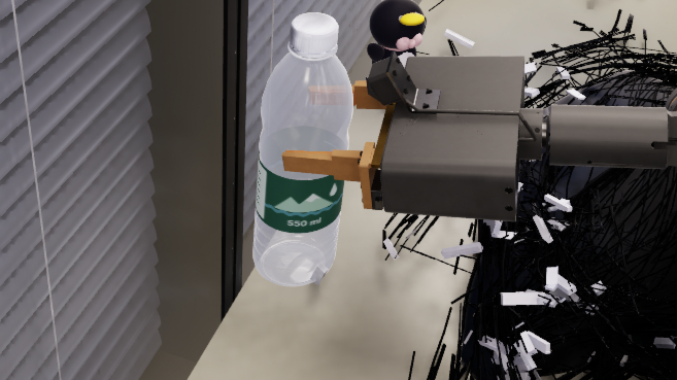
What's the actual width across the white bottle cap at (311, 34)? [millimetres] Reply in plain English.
My estimate is 32 mm.
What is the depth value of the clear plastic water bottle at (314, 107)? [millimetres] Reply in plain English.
Around 695 mm.
